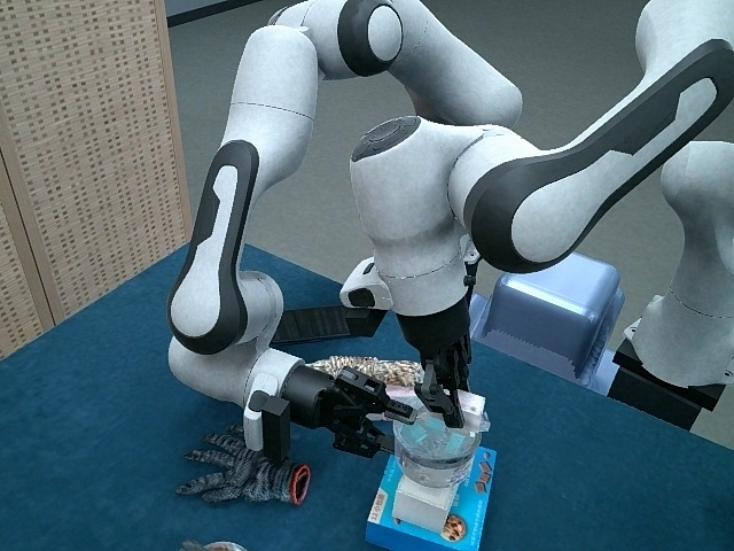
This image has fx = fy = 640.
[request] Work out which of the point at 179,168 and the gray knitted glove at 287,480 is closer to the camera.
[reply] gray knitted glove at 287,480
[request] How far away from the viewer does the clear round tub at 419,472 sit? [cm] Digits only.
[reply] 75.9
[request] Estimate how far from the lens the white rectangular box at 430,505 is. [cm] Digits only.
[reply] 75.3
